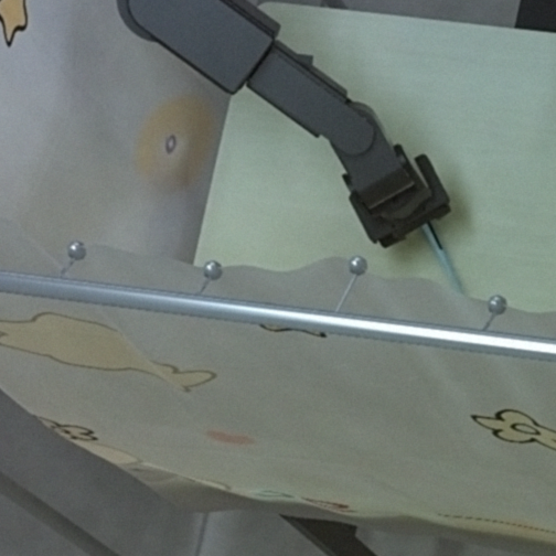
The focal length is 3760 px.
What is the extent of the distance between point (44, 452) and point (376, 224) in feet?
3.76

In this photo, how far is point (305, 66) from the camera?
163.35 inches

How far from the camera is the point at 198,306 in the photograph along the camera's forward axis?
3.26 meters

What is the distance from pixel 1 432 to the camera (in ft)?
17.41

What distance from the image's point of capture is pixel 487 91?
444.5 cm

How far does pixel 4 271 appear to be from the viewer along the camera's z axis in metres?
3.32

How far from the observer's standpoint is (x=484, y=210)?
14.438ft

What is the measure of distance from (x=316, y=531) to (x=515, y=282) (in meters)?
0.59

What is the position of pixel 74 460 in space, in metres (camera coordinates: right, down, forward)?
(-0.285, 0.256, 5.264)

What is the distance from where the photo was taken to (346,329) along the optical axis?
321.5 centimetres

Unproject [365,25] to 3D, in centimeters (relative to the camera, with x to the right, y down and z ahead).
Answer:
(10.5, -30.3, 451.4)

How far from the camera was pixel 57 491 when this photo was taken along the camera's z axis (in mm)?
5257

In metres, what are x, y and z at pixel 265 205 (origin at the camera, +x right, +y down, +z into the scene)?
(-0.015, -0.086, 4.481)

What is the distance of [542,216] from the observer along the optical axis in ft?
14.36
